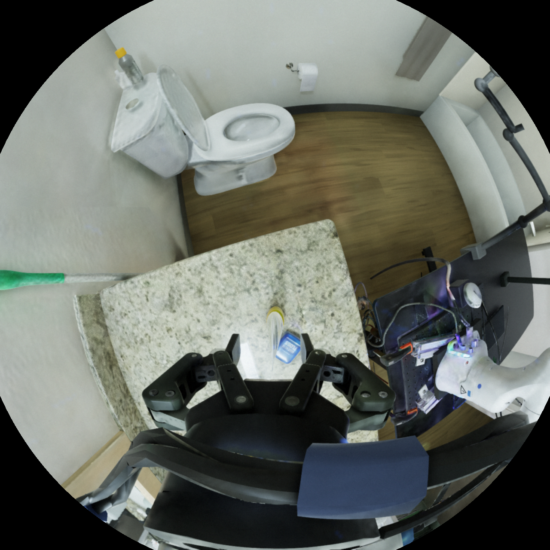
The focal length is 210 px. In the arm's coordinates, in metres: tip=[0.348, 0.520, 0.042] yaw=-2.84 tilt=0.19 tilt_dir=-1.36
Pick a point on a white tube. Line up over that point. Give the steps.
White tube: pixel (273, 329)
Going straight down, the gripper lands at: (270, 332)
Offset right in the image ≈ 0.003 m
Offset up in the image ≈ 0.005 m
Image right, in the arm's axes = (cos(yaw), sin(yaw)) = (cos(-2.84), sin(-2.84)) = (-0.955, -0.297)
Image up, in the arm's axes = (-sin(yaw), cos(yaw)) = (0.297, -0.955)
Move = offset right · image right + offset up · image up = 0.003 · (-0.955, -0.297) + 0.005 · (0.297, -0.955) = (-0.001, -0.006) m
Target = tip + move = (0.348, 0.520) + (-0.001, -0.006) = (0.347, 0.514) m
Length of the move = √((-0.001)² + (-0.006)²) = 0.006 m
Lined up to begin with (within 0.02 m)? 0.006 < 0.02, so yes
